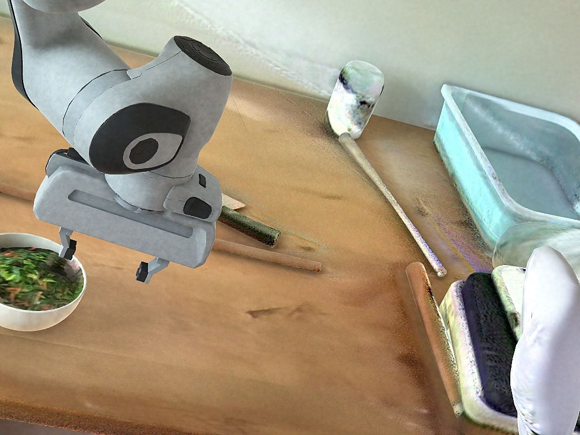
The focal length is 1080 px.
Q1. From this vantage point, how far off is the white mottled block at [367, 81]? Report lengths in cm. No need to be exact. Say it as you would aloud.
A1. one hundred eighty-five centimetres

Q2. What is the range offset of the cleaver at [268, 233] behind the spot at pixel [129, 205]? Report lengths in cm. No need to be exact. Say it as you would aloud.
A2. forty-one centimetres

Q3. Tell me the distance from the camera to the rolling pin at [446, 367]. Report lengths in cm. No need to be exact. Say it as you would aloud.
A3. one hundred forty-four centimetres

